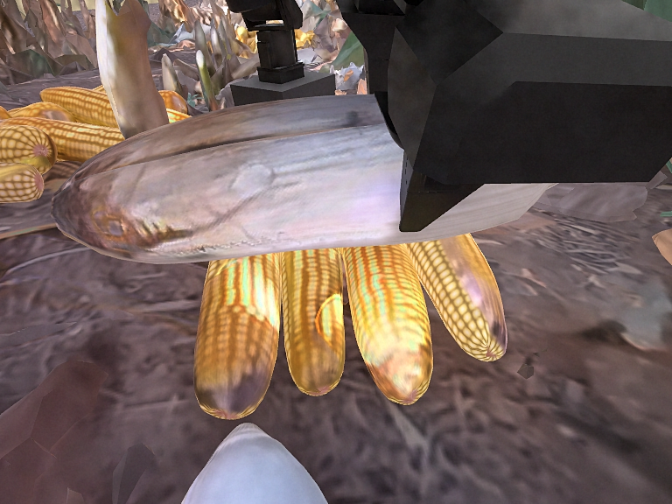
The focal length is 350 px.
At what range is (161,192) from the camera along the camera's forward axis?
0.150 m

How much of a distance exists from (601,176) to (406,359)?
0.438 ft

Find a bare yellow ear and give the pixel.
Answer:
(315,300)

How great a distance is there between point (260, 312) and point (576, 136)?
7.03 inches

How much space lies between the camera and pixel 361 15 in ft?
0.550

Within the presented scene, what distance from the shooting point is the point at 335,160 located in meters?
0.152

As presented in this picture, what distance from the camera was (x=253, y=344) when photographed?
7.63 inches

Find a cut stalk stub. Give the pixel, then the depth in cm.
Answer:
[120, 80], 25.8 cm

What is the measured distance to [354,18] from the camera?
6.63 inches

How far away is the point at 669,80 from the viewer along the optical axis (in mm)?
64

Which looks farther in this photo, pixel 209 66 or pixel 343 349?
pixel 209 66

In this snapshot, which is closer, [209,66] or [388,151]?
[388,151]

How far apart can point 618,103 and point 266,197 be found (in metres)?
0.120

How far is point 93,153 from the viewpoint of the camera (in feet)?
1.311

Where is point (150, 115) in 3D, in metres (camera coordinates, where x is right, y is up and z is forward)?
(-0.144, 0.107, 0.273)

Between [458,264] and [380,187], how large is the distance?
0.112m

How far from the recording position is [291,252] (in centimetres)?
26.3

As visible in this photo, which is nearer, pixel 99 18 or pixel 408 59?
pixel 408 59

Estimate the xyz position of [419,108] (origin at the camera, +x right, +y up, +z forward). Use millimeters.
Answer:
(17, 30, 73)
